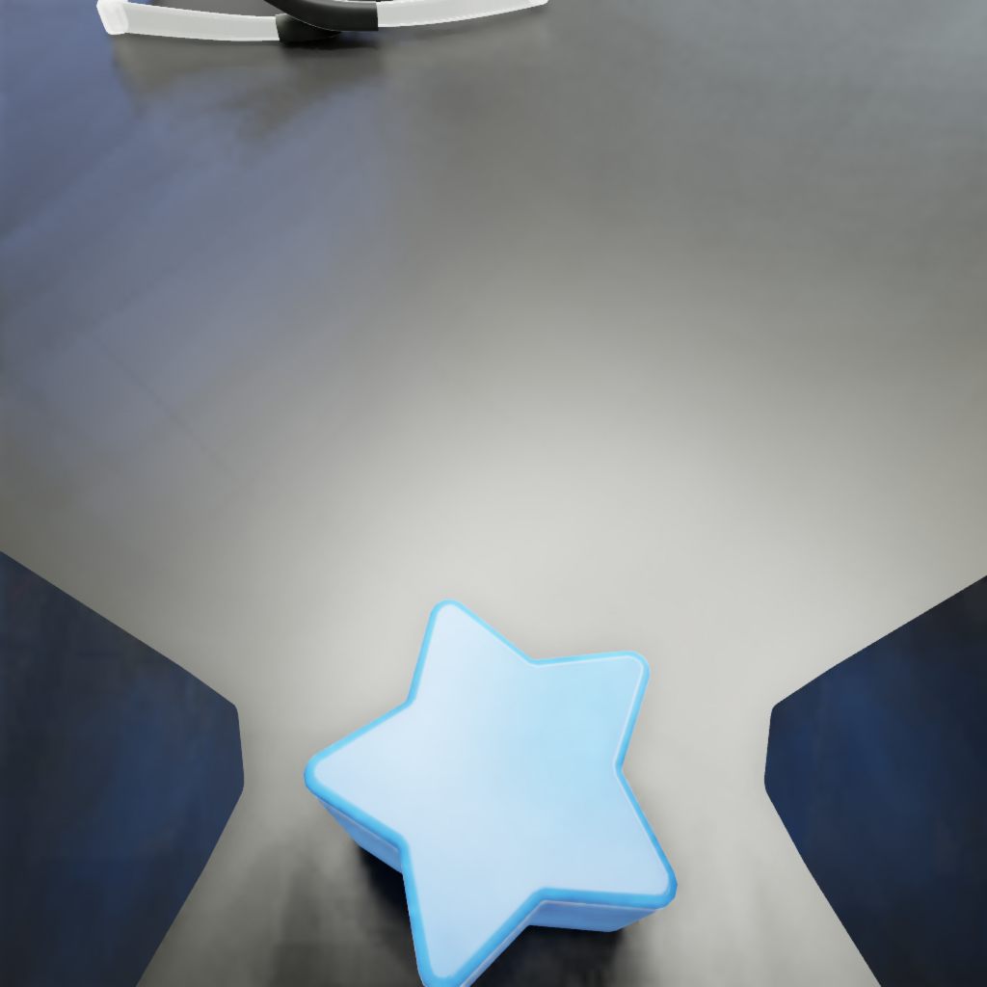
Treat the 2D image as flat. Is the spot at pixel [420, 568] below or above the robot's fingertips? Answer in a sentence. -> In the 2D image, the spot at pixel [420, 568] is above the robot's fingertips.
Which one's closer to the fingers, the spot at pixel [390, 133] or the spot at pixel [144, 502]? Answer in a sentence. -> Between the spot at pixel [144, 502] and the spot at pixel [390, 133], the end-of-arm tool is nearest to the spot at pixel [144, 502].
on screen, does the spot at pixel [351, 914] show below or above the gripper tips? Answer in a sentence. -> In the photo, the spot at pixel [351, 914] is below the gripper tips.
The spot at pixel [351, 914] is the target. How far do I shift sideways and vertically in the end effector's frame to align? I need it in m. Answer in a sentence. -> The alignment correction needed for the spot at pixel [351, 914] in the end effector's frame is 0.023 m left and 0.035 m down.
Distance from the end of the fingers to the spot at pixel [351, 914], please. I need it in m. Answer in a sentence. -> The distance separating the spot at pixel [351, 914] from the fingertips is 0.043 m.
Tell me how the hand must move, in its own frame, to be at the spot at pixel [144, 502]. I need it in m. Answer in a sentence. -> Measured from the fingertips in the gripper's frame, the spot at pixel [144, 502] lies 0.071 m left, 0.014 m up and 0.063 m forward.
